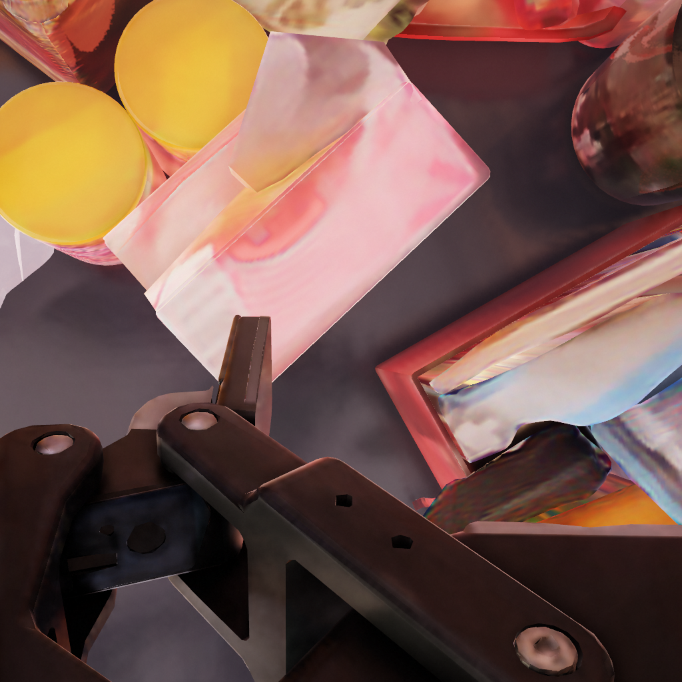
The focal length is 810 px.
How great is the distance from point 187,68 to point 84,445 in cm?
26.4

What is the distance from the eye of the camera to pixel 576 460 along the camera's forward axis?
341mm

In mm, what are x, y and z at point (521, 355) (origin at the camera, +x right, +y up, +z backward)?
(72, -6, -323)

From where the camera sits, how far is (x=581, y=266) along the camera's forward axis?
0.375 m

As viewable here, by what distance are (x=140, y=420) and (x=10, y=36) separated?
0.326 metres

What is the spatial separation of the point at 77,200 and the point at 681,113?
25.0cm

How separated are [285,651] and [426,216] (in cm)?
16.9

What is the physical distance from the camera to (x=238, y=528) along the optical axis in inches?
3.84

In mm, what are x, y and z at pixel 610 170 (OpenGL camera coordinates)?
(139, 88, -418)

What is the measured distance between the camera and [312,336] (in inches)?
9.53

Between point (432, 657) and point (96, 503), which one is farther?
point (96, 503)

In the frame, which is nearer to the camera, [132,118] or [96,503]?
[96,503]

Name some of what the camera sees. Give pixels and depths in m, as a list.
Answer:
- red box (609, 251): 0.371 m

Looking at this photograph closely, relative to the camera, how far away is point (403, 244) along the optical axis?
245 mm

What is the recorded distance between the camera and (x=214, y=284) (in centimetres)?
23.9

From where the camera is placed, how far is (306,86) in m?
0.247

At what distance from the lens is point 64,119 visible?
13.03 inches

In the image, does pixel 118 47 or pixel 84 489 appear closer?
pixel 84 489
